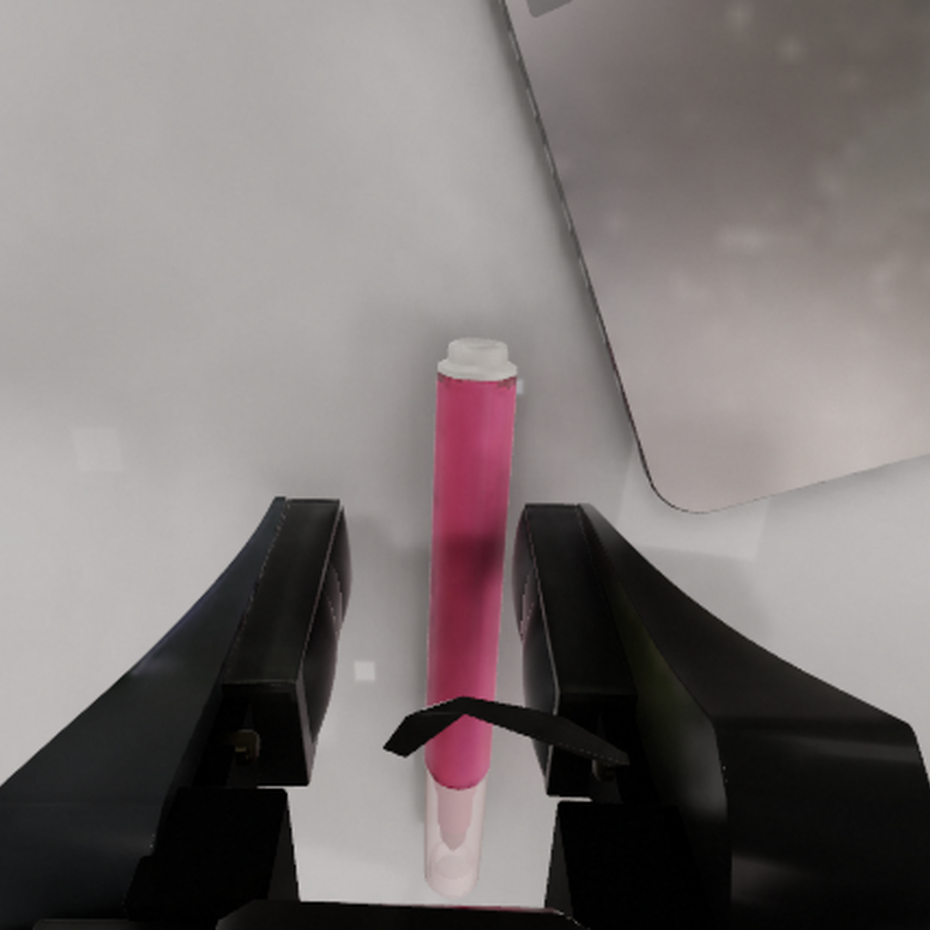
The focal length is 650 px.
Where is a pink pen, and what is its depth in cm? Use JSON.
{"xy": [467, 471], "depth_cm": 12.0}
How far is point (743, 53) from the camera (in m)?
0.099
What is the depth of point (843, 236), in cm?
10.5
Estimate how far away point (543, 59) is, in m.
0.103
